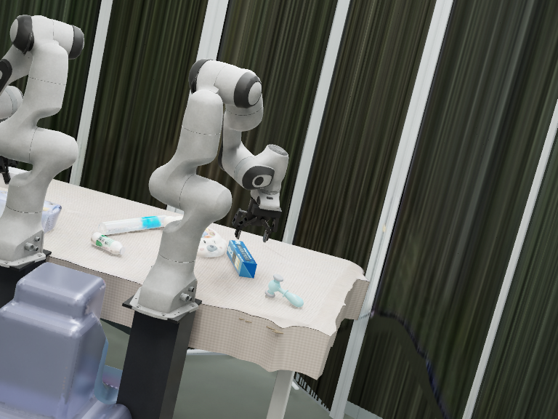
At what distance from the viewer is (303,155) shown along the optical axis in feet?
15.300

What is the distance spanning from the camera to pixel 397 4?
4.247 metres

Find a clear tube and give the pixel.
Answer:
(137,221)

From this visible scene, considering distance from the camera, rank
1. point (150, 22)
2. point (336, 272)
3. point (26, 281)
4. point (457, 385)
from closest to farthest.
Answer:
point (26, 281), point (336, 272), point (457, 385), point (150, 22)

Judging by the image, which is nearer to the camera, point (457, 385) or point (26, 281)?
point (26, 281)

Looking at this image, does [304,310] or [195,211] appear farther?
[304,310]

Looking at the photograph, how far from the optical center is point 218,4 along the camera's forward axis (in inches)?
168.75

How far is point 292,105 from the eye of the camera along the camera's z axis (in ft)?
14.990

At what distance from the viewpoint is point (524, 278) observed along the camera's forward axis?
393.9 cm

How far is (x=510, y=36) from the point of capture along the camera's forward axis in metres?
3.910

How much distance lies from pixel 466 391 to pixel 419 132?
0.962 m

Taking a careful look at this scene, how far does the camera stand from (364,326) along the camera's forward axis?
4.366 metres

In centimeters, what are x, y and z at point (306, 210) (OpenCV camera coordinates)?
(11.2, 0.4, 468.1)

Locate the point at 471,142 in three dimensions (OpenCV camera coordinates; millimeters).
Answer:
(681, -236, 4038)

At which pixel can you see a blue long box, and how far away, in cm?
(241, 265), 365.5 cm

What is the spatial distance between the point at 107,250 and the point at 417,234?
1.208 meters

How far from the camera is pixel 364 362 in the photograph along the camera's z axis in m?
4.393

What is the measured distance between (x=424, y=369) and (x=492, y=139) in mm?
905

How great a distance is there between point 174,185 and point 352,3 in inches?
61.67
